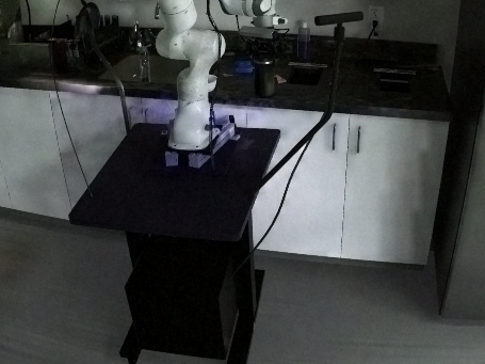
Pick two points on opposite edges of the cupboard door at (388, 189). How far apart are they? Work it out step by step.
True size ≈ 39.7 cm
Endpoints: (345, 186), (438, 193)
Size in the image = √((438 − 345)² + (193 − 186)²) = 93 px
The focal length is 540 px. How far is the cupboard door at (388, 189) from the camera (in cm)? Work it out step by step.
Distance = focal length × true size ÷ size in the image = 540 × 39.7 ÷ 93 = 230.5 cm
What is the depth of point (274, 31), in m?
1.976
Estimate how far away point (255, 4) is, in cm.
190.6
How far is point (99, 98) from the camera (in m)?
2.240
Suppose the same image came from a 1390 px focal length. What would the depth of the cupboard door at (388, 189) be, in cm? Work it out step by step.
Distance = focal length × true size ÷ size in the image = 1390 × 39.7 ÷ 93 = 593.4 cm
